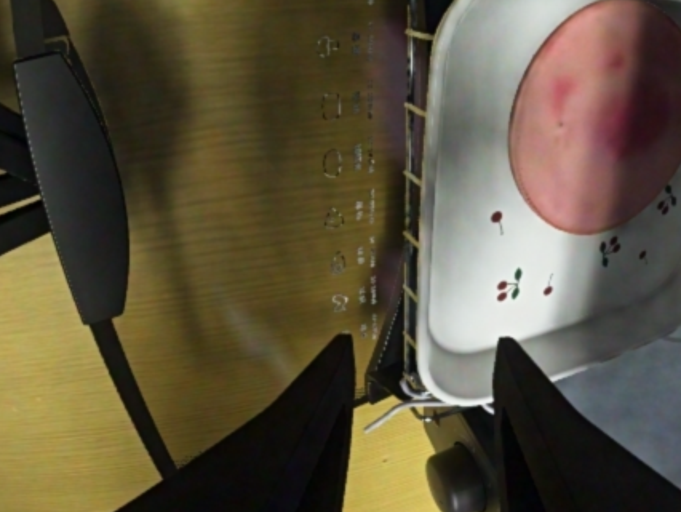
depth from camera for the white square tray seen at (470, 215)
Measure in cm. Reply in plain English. The distance between the camera and the white square tray seen at (470, 215) comes out to 15.1 centimeters.
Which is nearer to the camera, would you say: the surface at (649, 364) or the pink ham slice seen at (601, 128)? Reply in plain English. Weighing the surface at (649, 364) against the pink ham slice seen at (601, 128) for camera distance, the nearer is the pink ham slice seen at (601, 128).
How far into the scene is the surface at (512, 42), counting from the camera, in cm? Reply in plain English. Along the camera's viewing axis, the surface at (512, 42) is 12.5 centimeters out.
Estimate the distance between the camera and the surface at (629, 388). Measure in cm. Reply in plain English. The surface at (629, 388) has a depth from the camera of 21.1 centimeters.
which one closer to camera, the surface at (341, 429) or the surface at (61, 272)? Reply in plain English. In this photo, of the surface at (341, 429) and the surface at (61, 272), the one closer to the camera is the surface at (341, 429).
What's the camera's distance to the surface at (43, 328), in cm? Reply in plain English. The photo places the surface at (43, 328) at a depth of 22.5 centimeters.
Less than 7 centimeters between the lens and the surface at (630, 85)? no
